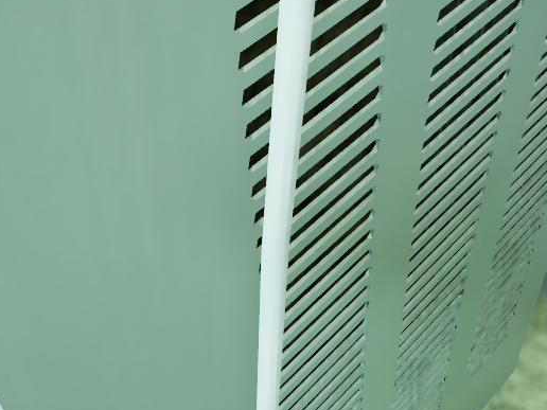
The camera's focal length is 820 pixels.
As seen in the photo, which lies farther from the camera: the spot at pixel <164, 407> or the spot at pixel <30, 36>? Tell me briefly. The spot at pixel <164, 407> sits farther back.
How far does the spot at pixel <189, 368> lie from the point of view of this shot (inches)? Tell me briefly. 12.2 inches.
For this image, determine the depth of the spot at pixel <16, 381>. (Unit: inches) Tell me briefly. It's roughly 9.3 inches from the lens.
What's the as-the-crow-flies distance from the spot at pixel <488, 309> to the spot at pixel <189, 368> (inches)? Tell me briefly. It's about 14.4 inches.
